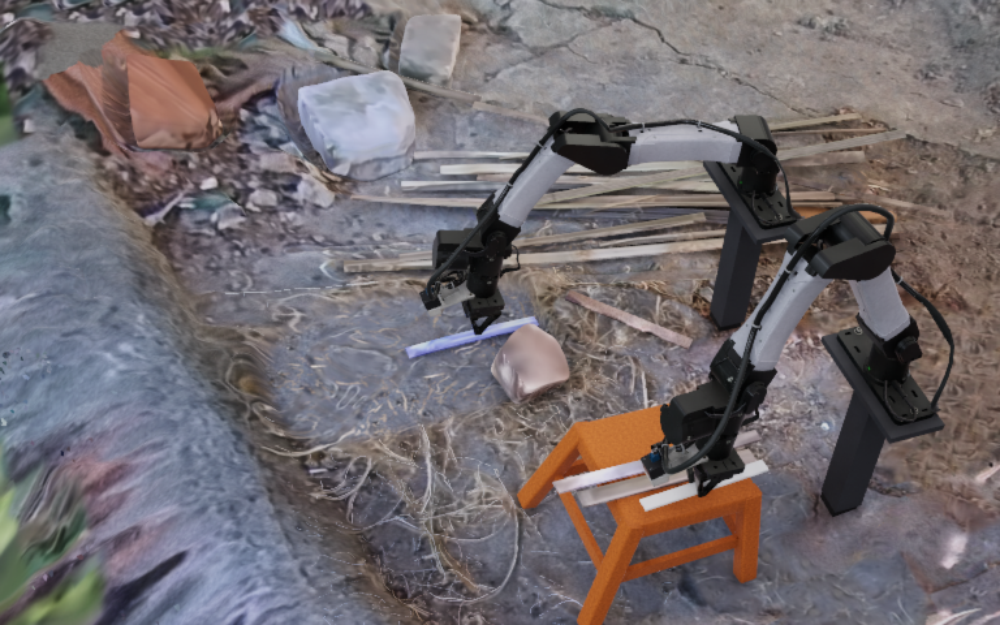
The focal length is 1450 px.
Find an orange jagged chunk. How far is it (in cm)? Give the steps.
Pixel: (159, 110)
Opposite edges: (129, 100), (212, 100)
Span in the image = 212 - 129 = 83 px
True span ~ 17.5 cm
Distance from the camera = focal length * true span / span in the image = 1450 * 17.5 / 83 = 305.7 cm
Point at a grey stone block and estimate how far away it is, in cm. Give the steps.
Pixel: (440, 50)
Opposite edges: (402, 40), (459, 53)
Span in the image = sqrt((459 - 402)**2 + (53 - 40)**2) = 58 px
True span ~ 14.0 cm
Distance from the camera = focal length * true span / span in the image = 1450 * 14.0 / 58 = 350.0 cm
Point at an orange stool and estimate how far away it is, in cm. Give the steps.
Pixel: (626, 537)
Opposite edges: (591, 557), (758, 544)
Span in the image = sqrt((758 - 591)**2 + (557 - 544)**2) = 168 px
True span ~ 27.9 cm
Distance from the camera = focal length * true span / span in the image = 1450 * 27.9 / 168 = 240.8 cm
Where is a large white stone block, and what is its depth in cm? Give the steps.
Pixel: (363, 106)
Opposite edges: (310, 140), (413, 116)
Span in the image = sqrt((413 - 310)**2 + (140 - 116)**2) = 106 px
True span ~ 22.9 cm
Distance from the camera = focal length * true span / span in the image = 1450 * 22.9 / 106 = 313.3 cm
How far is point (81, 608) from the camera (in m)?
2.482
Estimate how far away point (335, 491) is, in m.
2.532
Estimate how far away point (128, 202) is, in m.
2.999
